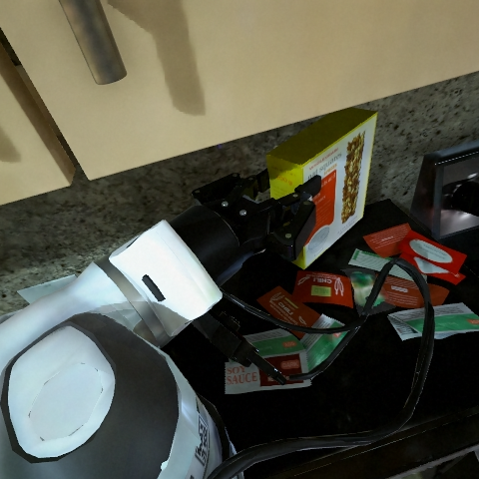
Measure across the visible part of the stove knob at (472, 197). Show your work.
Physical size ≈ 5.2 cm
Endpoints: (468, 213), (477, 181)
Apparent size = √((477 − 468)² + (213 − 181)²) = 33 px
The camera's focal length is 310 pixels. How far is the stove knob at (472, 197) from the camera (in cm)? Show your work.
Depth = focal length × physical size ÷ apparent size = 310 × 5.2 ÷ 33 = 48.8 cm
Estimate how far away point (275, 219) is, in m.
0.304
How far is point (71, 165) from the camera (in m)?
0.173
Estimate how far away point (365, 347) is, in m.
0.361
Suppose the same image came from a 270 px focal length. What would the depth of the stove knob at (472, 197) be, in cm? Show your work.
Depth = focal length × physical size ÷ apparent size = 270 × 5.2 ÷ 33 = 42.5 cm
